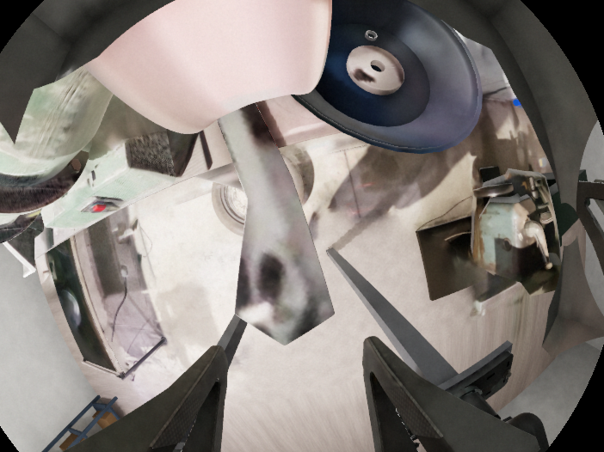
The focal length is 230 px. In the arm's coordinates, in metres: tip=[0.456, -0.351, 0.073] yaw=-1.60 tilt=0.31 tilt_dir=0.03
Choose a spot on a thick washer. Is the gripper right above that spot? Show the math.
Thick washer: pixel (381, 87)
Going straight down, the gripper lands at: (294, 287)
Offset right in the picture ≈ 0.084 m
Offset up in the picture ≈ 0.166 m
Picture right, in the arm's axes = (cos(yaw), sin(yaw)) = (cos(-1.60), sin(-1.60)) = (-0.029, -1.000)
Picture up, in the arm's axes = (-sin(yaw), cos(yaw)) = (1.000, -0.029)
Move = offset right × picture right + offset up × picture up = 0.084 × (-0.029, -1.000) + 0.166 × (1.000, -0.029) = (0.164, -0.089) m
New position = tip + move = (0.456, -0.351) + (0.164, -0.089) = (0.620, -0.440) m
Length of the move = √(0.164² + (-0.089)²) = 0.187 m
Lined up (within 0.02 m)? 0.187 ≥ 0.02, so no
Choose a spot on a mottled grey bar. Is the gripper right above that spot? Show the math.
Mottled grey bar: pixel (273, 222)
Going straight down, the gripper lands at: (294, 287)
Offset right in the picture ≈ -0.014 m
Offset up in the picture ≈ 0.054 m
Picture right, in the arm's axes = (cos(yaw), sin(yaw)) = (cos(-1.60), sin(-1.60)) = (-0.029, -1.000)
Picture up, in the arm's axes = (-sin(yaw), cos(yaw)) = (1.000, -0.029)
Move = offset right × picture right + offset up × picture up = -0.014 × (-0.029, -1.000) + 0.054 × (1.000, -0.029) = (0.054, 0.012) m
New position = tip + move = (0.456, -0.351) + (0.054, 0.012) = (0.510, -0.339) m
Length of the move = √(0.054² + 0.012²) = 0.055 m
Lined up (within 0.02 m)? 0.055 ≥ 0.02, so no
